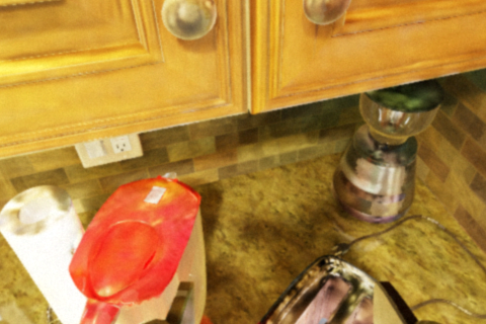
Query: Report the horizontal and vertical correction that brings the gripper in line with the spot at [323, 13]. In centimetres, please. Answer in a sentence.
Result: Move 2.5 cm right and 14.2 cm up.
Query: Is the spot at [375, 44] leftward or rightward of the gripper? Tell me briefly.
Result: Right for the spot at [375, 44].
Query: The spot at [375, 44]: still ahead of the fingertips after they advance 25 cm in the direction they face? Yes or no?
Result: No
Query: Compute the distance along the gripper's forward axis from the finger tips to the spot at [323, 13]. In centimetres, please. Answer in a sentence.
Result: I'd say 4.2 cm.
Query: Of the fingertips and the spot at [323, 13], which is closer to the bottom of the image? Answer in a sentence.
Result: The fingertips are nearer the bottom of the image than the spot at [323, 13].
